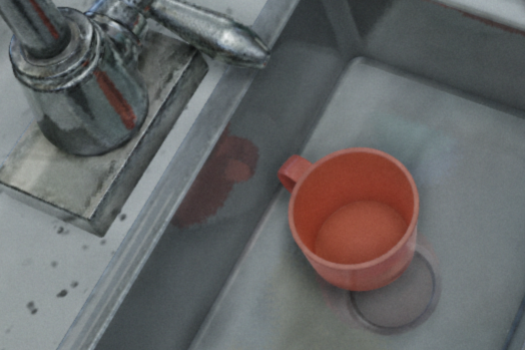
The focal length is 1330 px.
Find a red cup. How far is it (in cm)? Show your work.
Location: (373, 203)
Opposite edges: (343, 149), (361, 290)
Apparent span = sqrt((361 - 343)^2 + (290 - 149)^2) = 142 px
Real span ≈ 6.4 cm
Distance = focal length * real span / apparent span = 1330 * 6.4 / 142 = 59.9 cm
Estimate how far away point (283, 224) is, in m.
0.626
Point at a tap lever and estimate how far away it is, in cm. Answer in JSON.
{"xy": [229, 35], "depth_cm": 56.5}
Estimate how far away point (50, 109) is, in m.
0.529
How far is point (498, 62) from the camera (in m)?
0.619
